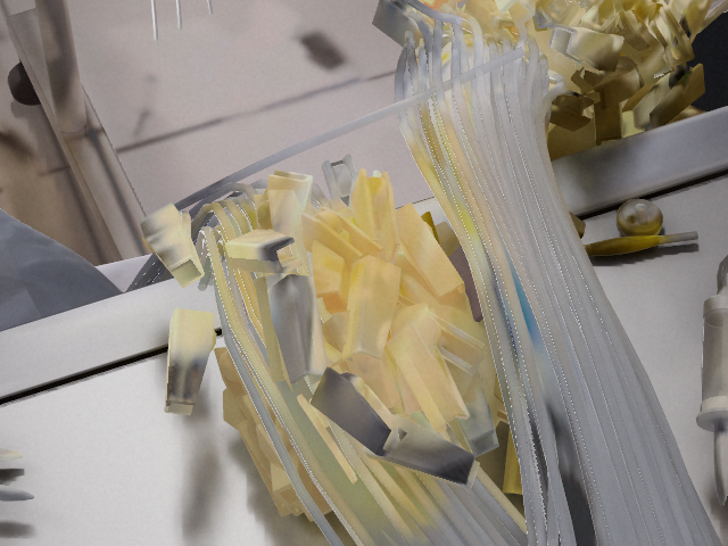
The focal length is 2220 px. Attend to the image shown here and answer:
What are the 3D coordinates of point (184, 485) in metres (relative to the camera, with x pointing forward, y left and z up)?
(0.752, 0.061, -0.072)

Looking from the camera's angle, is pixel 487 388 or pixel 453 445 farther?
pixel 487 388

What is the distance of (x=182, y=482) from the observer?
75.3cm

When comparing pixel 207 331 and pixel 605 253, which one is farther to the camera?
pixel 605 253

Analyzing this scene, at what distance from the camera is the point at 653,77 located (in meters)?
0.864

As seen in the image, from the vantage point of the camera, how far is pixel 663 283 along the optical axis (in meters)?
0.801

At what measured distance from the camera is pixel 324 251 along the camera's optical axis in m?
0.735

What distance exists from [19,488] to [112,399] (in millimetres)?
46

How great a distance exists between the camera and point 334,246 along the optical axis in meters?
0.731

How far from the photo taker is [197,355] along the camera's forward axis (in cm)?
73.3

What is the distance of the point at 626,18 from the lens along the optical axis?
827mm

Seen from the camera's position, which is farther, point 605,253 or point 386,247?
point 605,253

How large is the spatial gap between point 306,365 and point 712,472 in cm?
15.3

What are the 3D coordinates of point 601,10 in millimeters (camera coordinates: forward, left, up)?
(827, -88, 98)

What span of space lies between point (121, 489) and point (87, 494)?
0.012m

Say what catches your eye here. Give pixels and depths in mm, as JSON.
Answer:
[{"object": "thin yellow tube", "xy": [614, 243], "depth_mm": 805}, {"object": "small round ball", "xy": [631, 216], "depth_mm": 812}]

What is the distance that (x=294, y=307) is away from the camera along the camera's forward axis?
704 mm

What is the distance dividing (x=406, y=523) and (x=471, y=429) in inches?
1.63
